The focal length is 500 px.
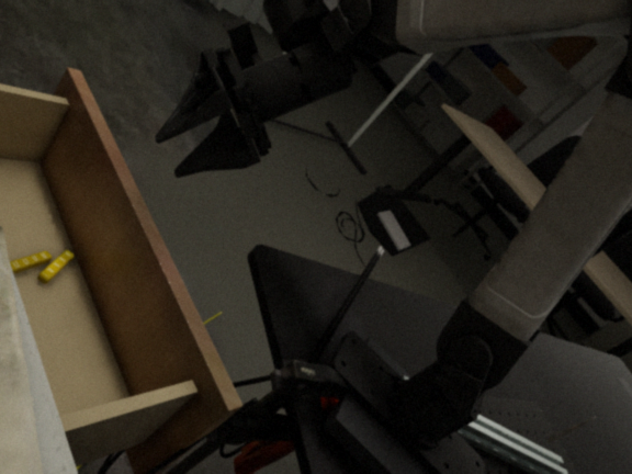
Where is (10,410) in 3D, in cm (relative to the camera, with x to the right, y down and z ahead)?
(-17.4, 9.9, 28.2)

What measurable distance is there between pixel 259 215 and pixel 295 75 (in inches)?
71.04

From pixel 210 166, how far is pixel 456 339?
28.4 cm

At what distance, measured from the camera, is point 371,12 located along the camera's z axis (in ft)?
1.513

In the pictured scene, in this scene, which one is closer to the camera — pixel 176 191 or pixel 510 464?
pixel 510 464

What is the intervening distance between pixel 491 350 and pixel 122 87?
2209mm

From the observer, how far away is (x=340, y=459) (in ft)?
1.545

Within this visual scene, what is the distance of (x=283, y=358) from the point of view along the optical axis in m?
0.508

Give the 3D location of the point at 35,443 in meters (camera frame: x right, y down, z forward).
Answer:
(-0.158, 0.117, 0.280)

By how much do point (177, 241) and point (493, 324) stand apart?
1.530m

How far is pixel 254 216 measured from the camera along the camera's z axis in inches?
88.74

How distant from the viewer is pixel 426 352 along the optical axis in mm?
706

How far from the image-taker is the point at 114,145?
1.849ft

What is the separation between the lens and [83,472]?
1111 mm

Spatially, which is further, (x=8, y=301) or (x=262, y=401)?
(x=262, y=401)

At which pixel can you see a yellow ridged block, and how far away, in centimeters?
[29, 261], 52.8 centimeters

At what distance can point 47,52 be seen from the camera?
2.038 m

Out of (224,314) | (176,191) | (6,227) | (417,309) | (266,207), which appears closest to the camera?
(6,227)
